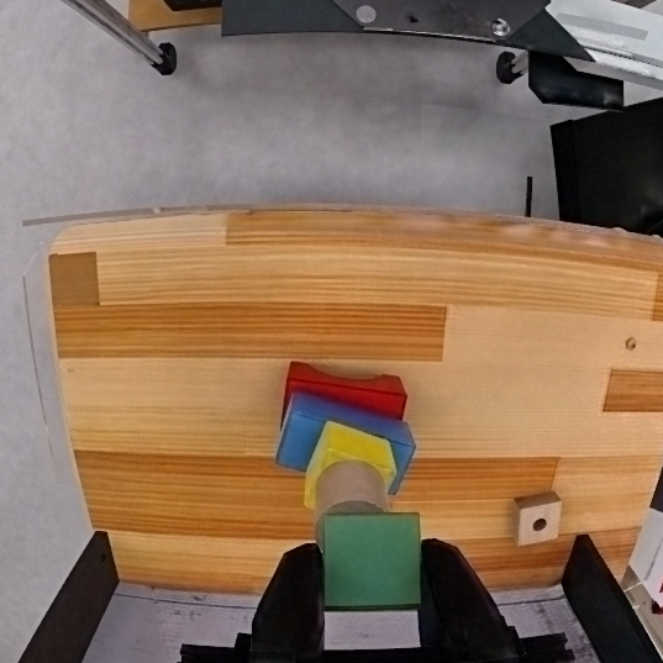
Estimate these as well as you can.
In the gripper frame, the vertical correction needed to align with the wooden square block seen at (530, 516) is 2.9in down.
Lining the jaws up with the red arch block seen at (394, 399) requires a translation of 0.8in right and 0.4in up.
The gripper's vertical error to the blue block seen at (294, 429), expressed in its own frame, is 0.3in up.
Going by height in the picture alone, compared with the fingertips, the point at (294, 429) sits higher.
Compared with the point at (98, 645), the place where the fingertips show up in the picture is higher.
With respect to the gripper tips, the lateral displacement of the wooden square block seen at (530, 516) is 4.5in right.
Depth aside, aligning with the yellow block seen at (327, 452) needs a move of 0.5in left and 0.5in up.
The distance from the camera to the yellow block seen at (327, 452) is 7.8in.
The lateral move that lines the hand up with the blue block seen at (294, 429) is 1.1in left.
